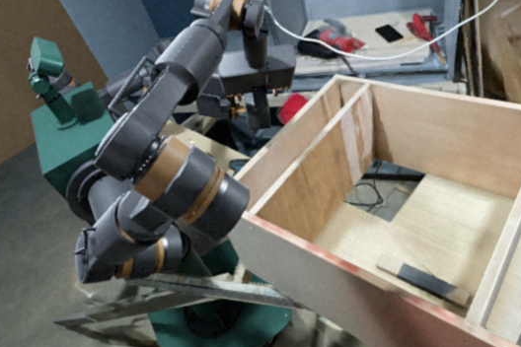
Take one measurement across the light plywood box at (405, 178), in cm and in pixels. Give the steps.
Actual span ≈ 60.8 cm
Endpoints: (361, 341), (430, 89)
Span in pixels = sqrt((430 - 361)^2 + (341 - 89)^2) = 261 px
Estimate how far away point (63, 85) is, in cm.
119.6
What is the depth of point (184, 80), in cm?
42.4
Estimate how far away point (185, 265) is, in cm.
125.8
